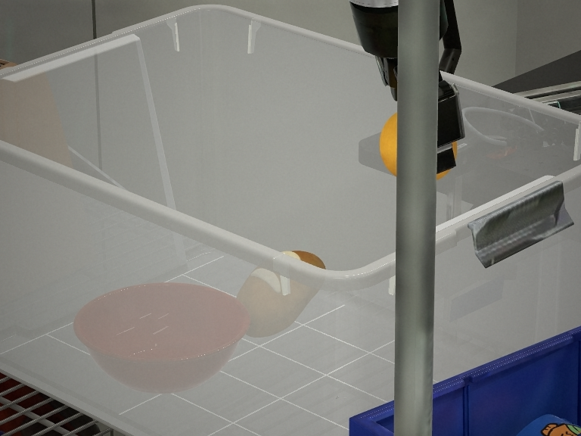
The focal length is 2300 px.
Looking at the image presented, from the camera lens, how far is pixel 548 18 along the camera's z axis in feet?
12.637

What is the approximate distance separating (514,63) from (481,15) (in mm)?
139

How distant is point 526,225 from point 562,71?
0.906m

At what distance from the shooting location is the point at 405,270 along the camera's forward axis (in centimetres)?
144.2

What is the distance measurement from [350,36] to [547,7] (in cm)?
47.7

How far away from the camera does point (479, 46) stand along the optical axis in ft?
12.275

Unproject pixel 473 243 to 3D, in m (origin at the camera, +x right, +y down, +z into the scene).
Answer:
(0.144, 0.020, 1.798)

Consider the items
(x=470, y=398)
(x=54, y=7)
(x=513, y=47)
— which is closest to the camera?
(x=470, y=398)

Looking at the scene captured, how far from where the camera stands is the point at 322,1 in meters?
3.443

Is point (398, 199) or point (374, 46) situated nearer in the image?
point (398, 199)

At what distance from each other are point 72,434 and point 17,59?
1126 millimetres

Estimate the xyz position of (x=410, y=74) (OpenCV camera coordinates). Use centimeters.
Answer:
(7.2, -8.6, 138.6)

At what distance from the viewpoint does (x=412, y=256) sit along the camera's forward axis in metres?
1.436

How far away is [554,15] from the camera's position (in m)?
3.860

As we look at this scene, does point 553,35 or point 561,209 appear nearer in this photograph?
point 561,209

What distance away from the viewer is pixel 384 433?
173.8 cm

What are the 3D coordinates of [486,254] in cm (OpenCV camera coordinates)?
(15.4, 2.9, 180.3)

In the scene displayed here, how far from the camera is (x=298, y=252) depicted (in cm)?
221.9

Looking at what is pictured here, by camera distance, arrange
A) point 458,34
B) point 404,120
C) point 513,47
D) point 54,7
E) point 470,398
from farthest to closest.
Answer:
1. point 513,47
2. point 54,7
3. point 458,34
4. point 470,398
5. point 404,120

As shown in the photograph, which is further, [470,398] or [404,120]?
[470,398]

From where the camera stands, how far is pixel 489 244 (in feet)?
5.936

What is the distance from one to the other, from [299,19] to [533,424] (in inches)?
65.31

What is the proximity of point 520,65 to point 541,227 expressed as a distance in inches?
79.16
